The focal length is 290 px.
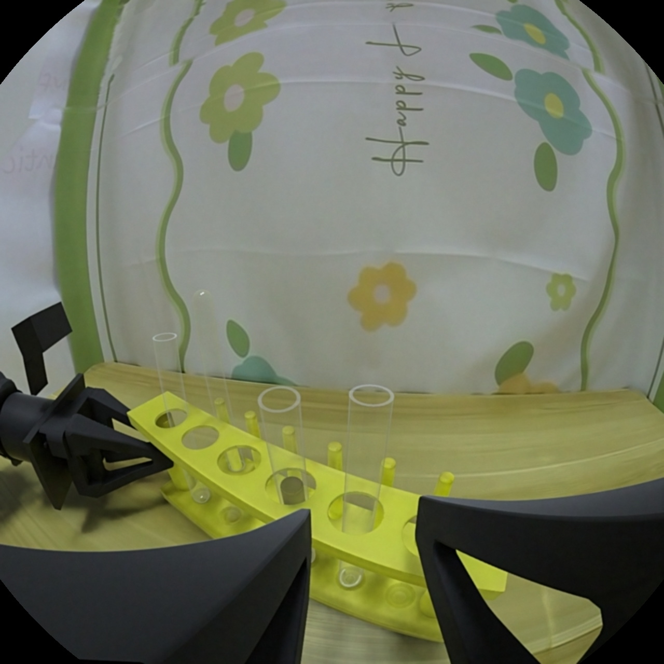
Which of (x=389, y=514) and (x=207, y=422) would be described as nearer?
(x=389, y=514)

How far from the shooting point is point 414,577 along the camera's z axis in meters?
0.070

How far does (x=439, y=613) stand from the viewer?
0.037 metres

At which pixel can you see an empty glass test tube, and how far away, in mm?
(369,417), 82 mm

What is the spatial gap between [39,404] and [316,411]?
0.285m

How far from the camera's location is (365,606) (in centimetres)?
10.6

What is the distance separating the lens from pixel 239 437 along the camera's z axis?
0.145 meters

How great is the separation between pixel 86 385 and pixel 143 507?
1.033 feet

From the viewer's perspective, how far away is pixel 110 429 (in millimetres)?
146

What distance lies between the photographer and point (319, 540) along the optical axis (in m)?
0.086

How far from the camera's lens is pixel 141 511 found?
165 mm

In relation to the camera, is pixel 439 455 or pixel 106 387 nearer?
pixel 439 455

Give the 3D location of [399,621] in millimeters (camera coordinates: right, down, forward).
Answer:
(36, 157, 94)

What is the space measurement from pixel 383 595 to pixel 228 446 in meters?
0.125

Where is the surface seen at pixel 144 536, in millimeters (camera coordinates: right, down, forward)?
(-142, 155, 143)

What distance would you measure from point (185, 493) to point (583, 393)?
520 millimetres

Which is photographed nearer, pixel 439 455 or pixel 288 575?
pixel 288 575

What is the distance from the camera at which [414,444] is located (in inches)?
10.36
